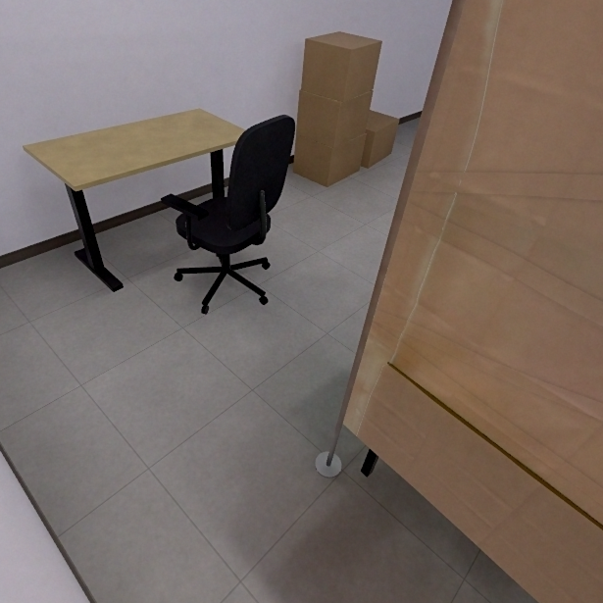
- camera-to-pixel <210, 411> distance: 2.03 m
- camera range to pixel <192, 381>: 2.15 m
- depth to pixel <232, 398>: 2.10 m
